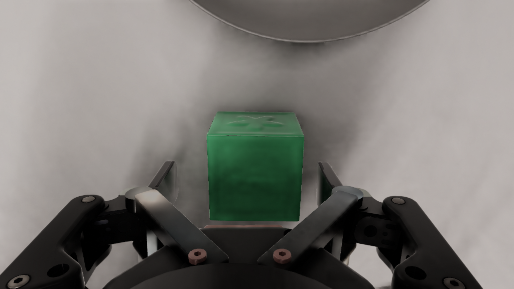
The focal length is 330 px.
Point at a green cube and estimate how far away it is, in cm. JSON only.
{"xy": [262, 181], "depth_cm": 19.2}
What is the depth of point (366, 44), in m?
0.218
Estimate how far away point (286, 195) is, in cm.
19.5
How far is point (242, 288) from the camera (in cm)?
6.2
